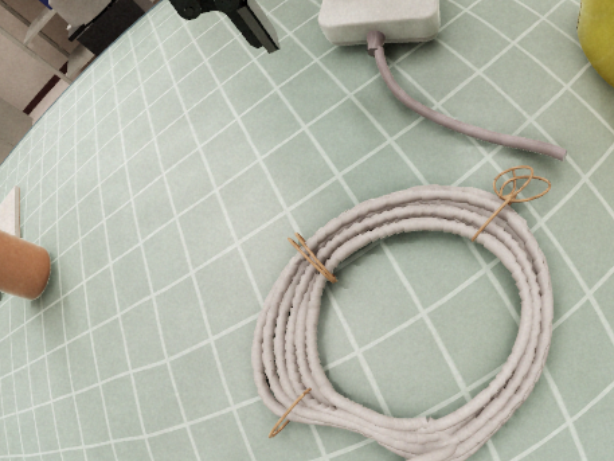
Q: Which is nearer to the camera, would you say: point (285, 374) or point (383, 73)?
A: Point (285, 374) is the nearer one.
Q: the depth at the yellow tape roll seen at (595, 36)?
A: 5.9 in, roughly.
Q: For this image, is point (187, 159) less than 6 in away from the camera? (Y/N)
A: N.
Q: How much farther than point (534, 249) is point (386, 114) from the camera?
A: 2.6 in more distance.
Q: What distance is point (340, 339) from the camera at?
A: Approximately 7.4 in.
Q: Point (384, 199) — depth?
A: It's 7.4 in away.
